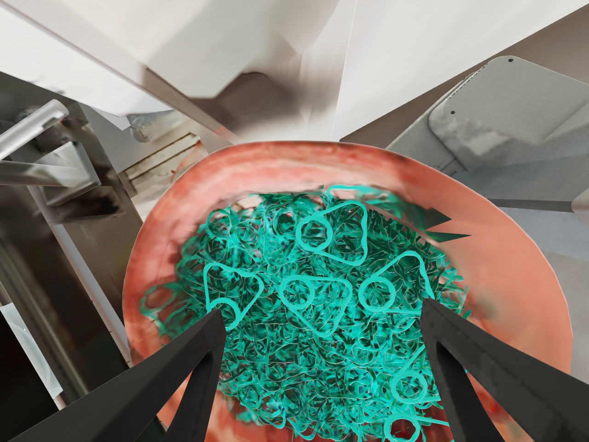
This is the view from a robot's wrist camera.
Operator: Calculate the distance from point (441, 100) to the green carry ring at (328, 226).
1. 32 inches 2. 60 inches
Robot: 1
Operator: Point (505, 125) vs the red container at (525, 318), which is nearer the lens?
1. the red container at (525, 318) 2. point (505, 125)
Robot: 1
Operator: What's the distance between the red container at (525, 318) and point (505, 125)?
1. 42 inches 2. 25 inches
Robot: 2
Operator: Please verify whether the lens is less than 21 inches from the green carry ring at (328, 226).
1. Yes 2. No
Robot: 1
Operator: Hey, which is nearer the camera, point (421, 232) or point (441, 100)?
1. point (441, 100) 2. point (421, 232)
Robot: 2
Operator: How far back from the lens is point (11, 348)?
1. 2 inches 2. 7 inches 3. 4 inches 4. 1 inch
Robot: 2
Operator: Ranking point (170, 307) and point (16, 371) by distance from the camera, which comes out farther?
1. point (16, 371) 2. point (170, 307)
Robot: 2
